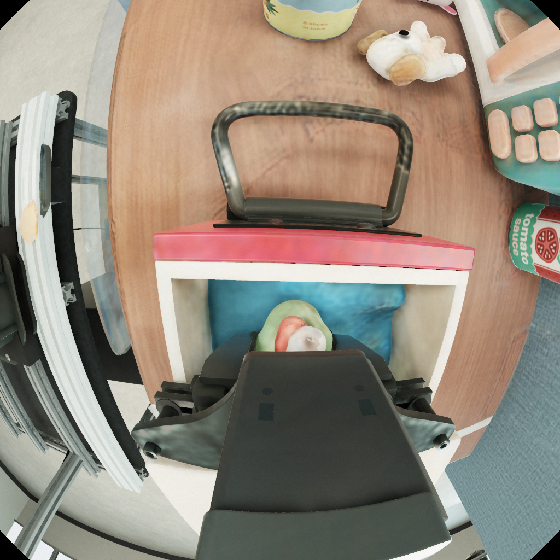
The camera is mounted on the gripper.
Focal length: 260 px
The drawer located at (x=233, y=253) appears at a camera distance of 3.0 inches.
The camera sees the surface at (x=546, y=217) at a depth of 4.6 inches.
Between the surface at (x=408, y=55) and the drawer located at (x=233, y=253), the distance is 6.0 inches.
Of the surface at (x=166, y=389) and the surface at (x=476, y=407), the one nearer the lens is the surface at (x=166, y=389).
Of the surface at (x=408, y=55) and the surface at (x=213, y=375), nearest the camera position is the surface at (x=213, y=375).
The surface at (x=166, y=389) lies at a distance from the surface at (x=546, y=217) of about 10.3 inches.
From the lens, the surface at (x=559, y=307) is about 5.8 inches away.
